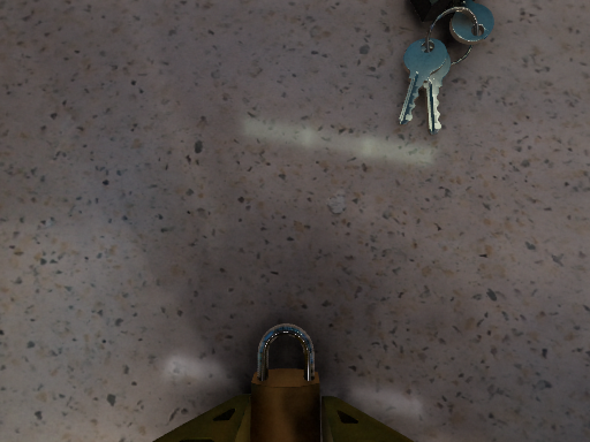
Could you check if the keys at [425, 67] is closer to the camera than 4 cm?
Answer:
No.
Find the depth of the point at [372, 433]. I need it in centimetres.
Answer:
Approx. 6 cm.
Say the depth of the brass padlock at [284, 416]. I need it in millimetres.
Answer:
Approx. 74 mm.
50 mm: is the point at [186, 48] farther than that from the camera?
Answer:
Yes.
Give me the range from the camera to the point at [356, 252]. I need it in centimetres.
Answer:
Approx. 9 cm.
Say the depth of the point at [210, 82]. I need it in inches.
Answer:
Approx. 4 in.
